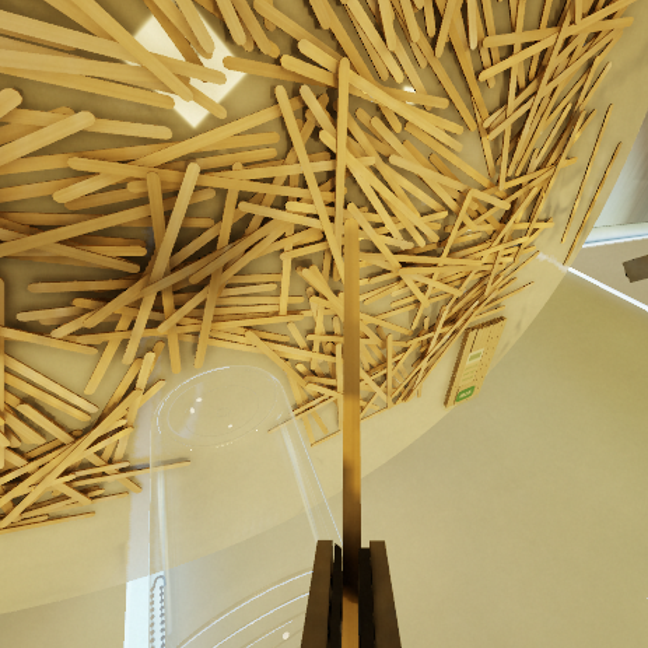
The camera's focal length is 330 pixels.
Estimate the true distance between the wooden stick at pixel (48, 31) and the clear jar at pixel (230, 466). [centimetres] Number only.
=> 21.1
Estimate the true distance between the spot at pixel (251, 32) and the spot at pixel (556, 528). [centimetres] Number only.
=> 64.3
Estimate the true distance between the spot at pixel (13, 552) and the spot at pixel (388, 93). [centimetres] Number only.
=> 43.5
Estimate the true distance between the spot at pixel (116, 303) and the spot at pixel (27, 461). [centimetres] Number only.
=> 13.5
